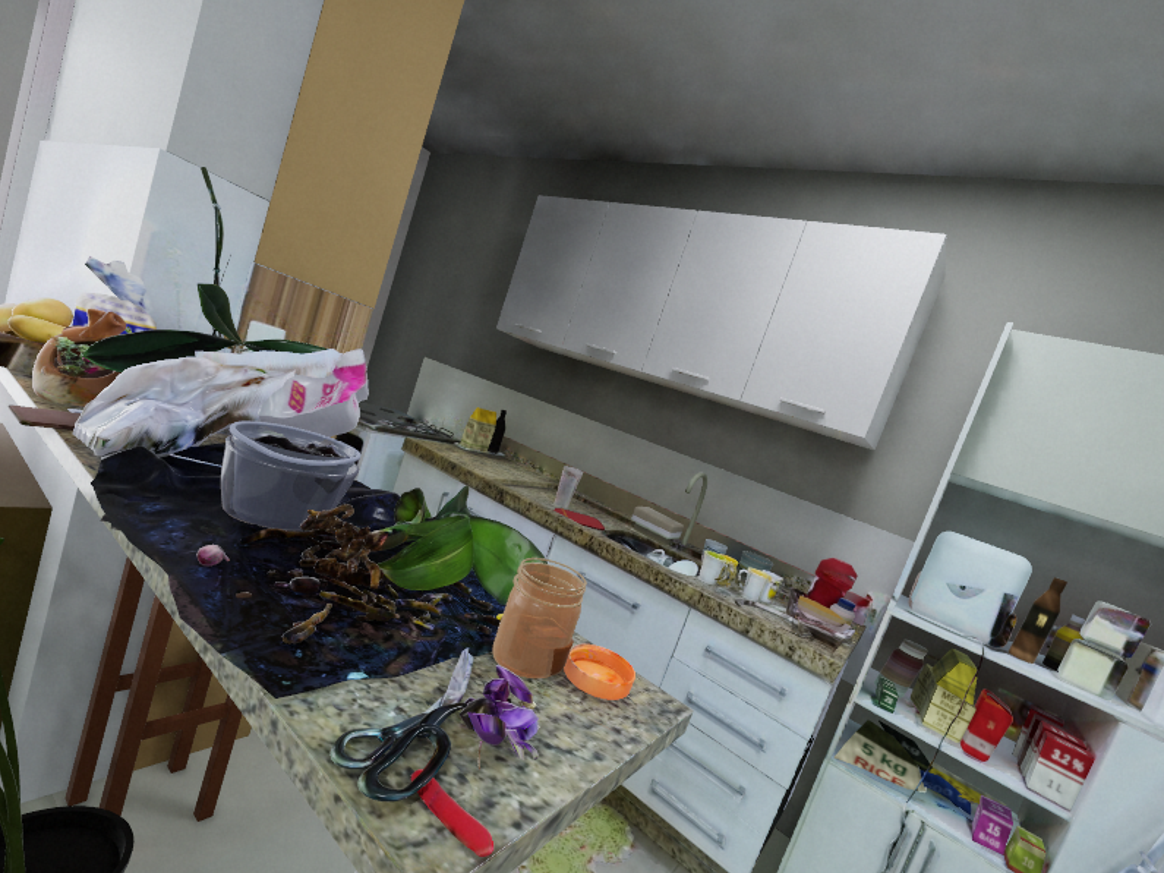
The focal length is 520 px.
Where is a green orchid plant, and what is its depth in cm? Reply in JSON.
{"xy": [451, 544], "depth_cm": 63.9}
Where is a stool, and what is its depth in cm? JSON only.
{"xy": [126, 596], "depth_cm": 122.6}
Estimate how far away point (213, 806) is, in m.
1.366
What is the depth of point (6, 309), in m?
0.908
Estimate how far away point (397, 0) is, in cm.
130.3
